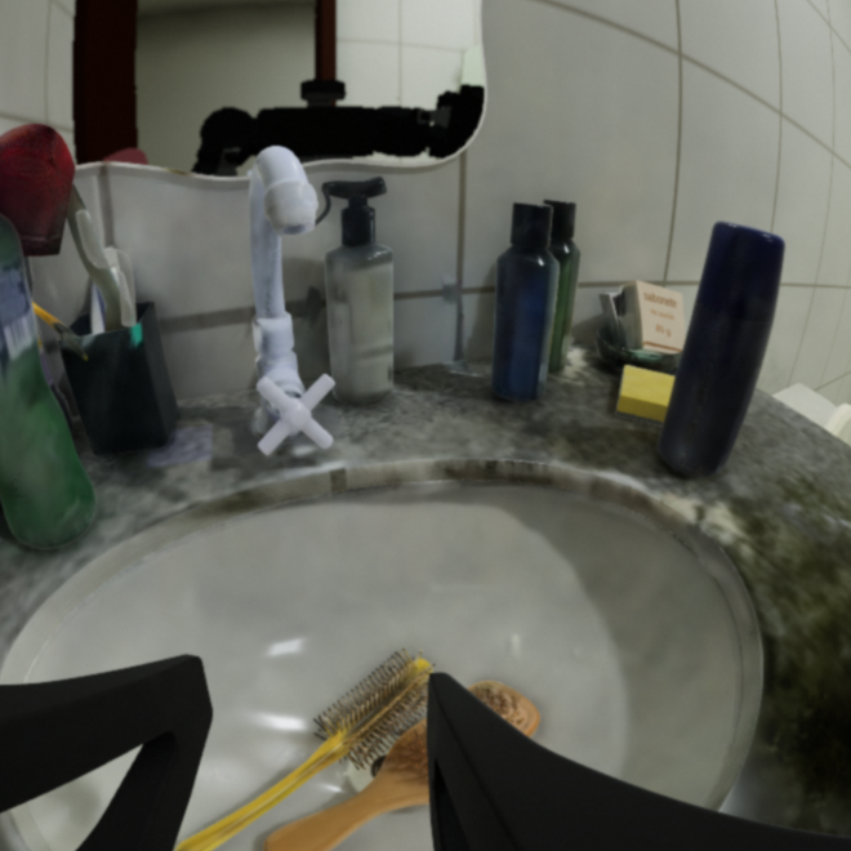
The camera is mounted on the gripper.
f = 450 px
[request] Relative to the gripper's current aim, how far over and up or down is the blue bottle at (535,276)? Reply in plain English.
[reply] Lining the jaws up with the blue bottle at (535,276) requires a translation of 11.5 cm to the right and 13.0 cm up.
[request] What is the distance between the camera and the yellow round brush at (201,842)? Reply in plain English.
[reply] The yellow round brush at (201,842) sits 12.2 cm from the camera.
[request] Move the jaws to point at the dark blue bottle at (693,405): how far each way? Reply in plain English.
[reply] Pointing the fingers straight at the dark blue bottle at (693,405) calls for a shift of 20.3 cm to the right and 3.9 cm up.
[request] Break down the path from the hand to the dark toothbrush holder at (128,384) into its three gripper-frame parts. Reply in plain English.
[reply] Getting the fingertips onto the dark toothbrush holder requires moving 16.4 cm to the left, 5.2 cm up and 20.6 cm forward.
